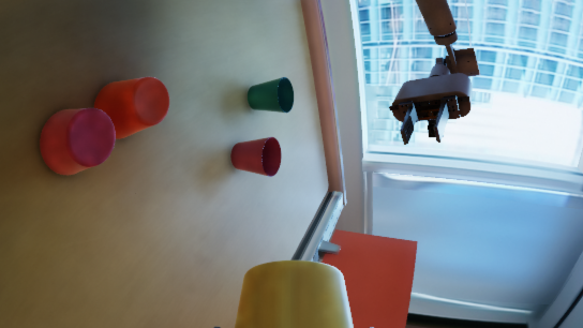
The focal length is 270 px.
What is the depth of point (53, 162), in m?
0.198
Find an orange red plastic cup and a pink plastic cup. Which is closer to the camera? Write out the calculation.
Orange red plastic cup: pixel (134, 102), depth ≈ 23.3 cm
Pink plastic cup: pixel (244, 157), depth ≈ 49.6 cm
Depths: 23.3 < 49.6
Answer: orange red plastic cup
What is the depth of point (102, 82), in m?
0.255
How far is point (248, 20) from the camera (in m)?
0.499
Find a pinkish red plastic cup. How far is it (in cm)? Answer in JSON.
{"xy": [83, 148], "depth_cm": 18.9}
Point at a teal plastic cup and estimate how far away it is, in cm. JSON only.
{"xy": [275, 100], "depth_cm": 50.6}
